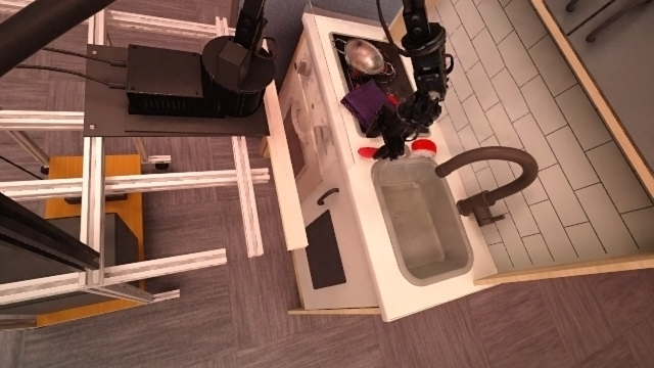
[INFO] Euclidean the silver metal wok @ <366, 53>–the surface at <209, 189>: 73.1 centimeters.
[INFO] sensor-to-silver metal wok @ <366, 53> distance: 66.9 centimeters.
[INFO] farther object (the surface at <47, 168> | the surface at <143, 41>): The surface at <143, 41>.
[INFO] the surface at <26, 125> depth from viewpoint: 39.6 centimeters.
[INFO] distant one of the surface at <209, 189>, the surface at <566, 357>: The surface at <566, 357>.
